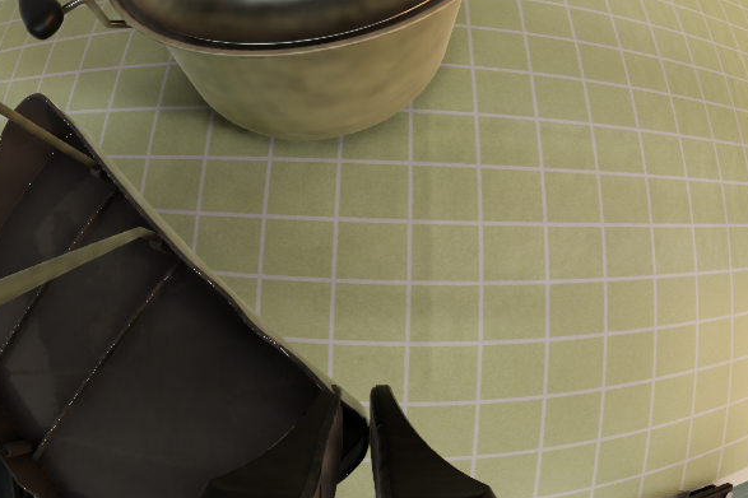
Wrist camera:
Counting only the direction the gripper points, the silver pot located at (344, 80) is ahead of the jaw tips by 0.09 meters.
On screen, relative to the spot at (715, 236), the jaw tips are lower.
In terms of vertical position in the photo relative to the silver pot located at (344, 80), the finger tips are further down.
